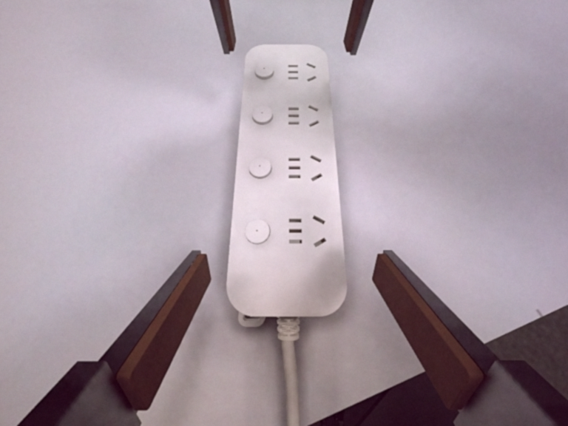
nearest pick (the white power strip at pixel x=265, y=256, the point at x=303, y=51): white power strip at pixel x=265, y=256
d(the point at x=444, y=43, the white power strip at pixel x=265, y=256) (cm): 29
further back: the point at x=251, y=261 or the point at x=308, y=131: point at x=308, y=131
